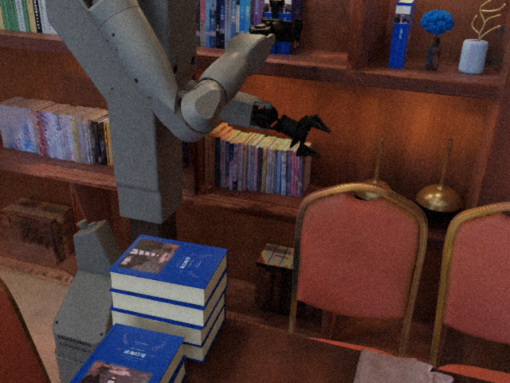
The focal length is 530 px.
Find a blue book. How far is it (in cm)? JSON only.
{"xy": [151, 262], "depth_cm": 113.3}
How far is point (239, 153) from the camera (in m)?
2.182
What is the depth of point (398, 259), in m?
1.641
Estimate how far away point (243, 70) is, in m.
1.467
